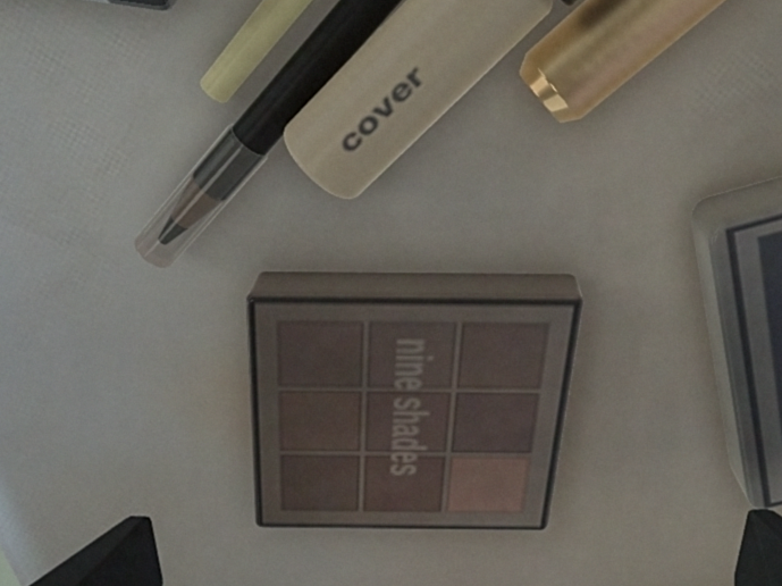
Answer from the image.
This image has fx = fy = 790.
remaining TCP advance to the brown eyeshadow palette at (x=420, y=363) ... 46 millimetres.
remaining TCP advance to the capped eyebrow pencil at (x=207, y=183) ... 47 millimetres.
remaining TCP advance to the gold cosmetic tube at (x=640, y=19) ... 43 millimetres.
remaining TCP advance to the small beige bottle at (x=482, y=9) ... 39 millimetres.
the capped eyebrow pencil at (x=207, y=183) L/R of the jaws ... Left.
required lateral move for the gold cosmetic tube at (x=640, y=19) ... Right.
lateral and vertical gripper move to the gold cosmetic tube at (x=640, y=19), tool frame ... Move 30 millimetres right and 66 millimetres up.
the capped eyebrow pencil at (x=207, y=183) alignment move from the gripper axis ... Move 42 millimetres left and 37 millimetres up.
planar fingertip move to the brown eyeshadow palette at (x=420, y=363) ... 5 millimetres left, then 1 millimetre up.
